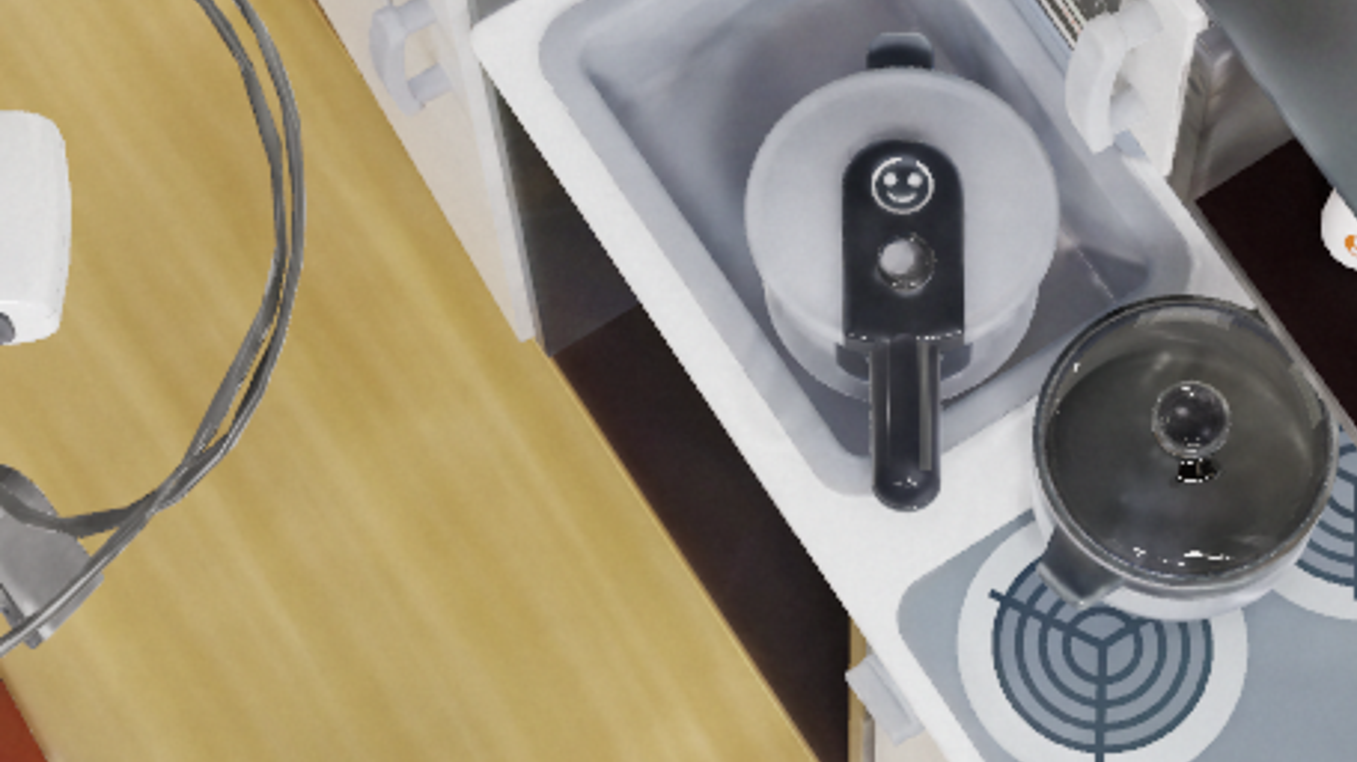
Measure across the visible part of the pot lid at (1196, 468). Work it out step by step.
Physical span ≈ 12.0 cm
Edges: (1092, 323), (1267, 567)
Apparent span = √((1267 − 1092)² + (567 − 323)²) = 300 px
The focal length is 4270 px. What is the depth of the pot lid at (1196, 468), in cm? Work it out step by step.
Depth = focal length × physical span / apparent span = 4270 × 12.0 / 300 = 170.8 cm
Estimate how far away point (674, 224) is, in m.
1.791
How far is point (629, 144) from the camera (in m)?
1.804
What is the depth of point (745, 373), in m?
1.771
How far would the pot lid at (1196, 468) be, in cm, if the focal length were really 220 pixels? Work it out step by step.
Depth = focal length × physical span / apparent span = 220 × 12.0 / 300 = 8.8 cm
